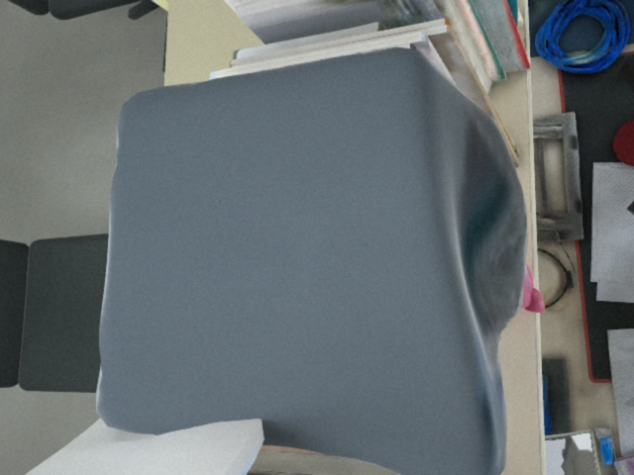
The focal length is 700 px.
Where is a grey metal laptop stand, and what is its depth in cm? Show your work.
Pixel: (574, 227)
Edge pixels: (555, 114), (560, 240)
Size in pixels = sqrt((560 - 555)**2 + (240 - 114)**2) = 126 px
Actual size ~ 23.4 cm
Distance from the camera = focal length * actual size / size in pixels = 700 * 23.4 / 126 = 130.0 cm
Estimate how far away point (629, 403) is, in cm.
118.1
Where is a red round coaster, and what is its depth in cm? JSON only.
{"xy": [627, 142], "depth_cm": 124.0}
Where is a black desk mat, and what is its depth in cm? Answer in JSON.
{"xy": [609, 98], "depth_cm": 127.2}
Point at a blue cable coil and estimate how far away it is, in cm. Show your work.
Pixel: (615, 8)
Edge pixels: (535, 36), (628, 36)
Size in pixels = 628 - 535 = 93 px
Actual size ~ 16.7 cm
Distance from the camera = focal length * actual size / size in pixels = 700 * 16.7 / 93 = 125.7 cm
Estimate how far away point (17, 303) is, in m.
2.130
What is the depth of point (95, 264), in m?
2.047
